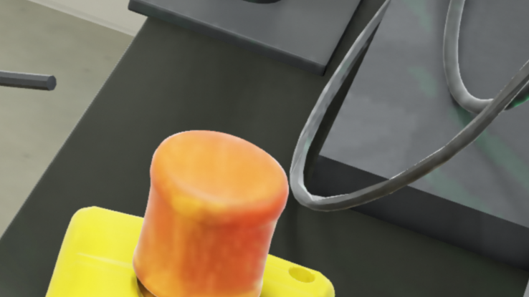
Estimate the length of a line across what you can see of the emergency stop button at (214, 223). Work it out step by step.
Physical span ~ 3.4 cm
Opposite edges: (147, 207), (271, 238)
Span in pixels = sqrt((271 - 147)**2 + (238 - 207)**2) = 128 px
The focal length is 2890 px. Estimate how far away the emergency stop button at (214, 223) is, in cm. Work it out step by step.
Distance from the camera = focal length * physical span / span in pixels = 2890 * 3.4 / 128 = 76.8 cm
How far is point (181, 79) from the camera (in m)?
1.004
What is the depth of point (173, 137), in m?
0.769
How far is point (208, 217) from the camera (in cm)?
75.1
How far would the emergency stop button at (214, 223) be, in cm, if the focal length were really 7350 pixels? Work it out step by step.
Distance from the camera = focal length * physical span / span in pixels = 7350 * 3.4 / 128 = 195.2 cm
